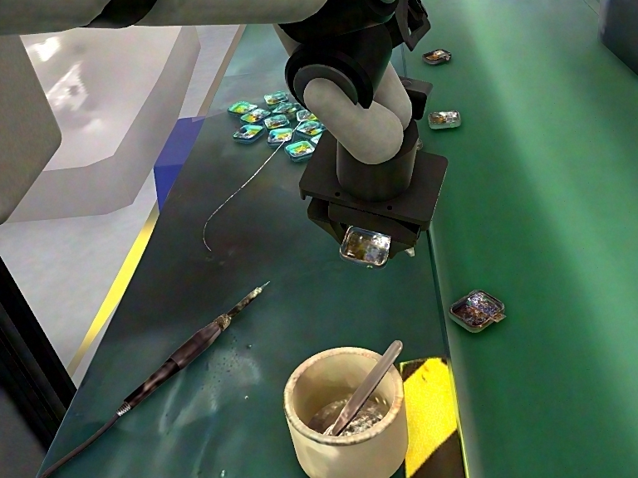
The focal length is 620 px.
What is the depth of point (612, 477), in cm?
42.9
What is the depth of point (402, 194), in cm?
45.7
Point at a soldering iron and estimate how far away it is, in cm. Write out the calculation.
Pixel: (195, 348)
Opposite edges: (118, 413), (268, 282)
Size in pixels = sqrt((268 - 118)**2 + (413 - 282)**2) = 199 px
Real size ~ 18.6 cm
Distance from the camera = focal length * real size / size in pixels = 620 * 18.6 / 199 = 57.9 cm
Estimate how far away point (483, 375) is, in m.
0.51
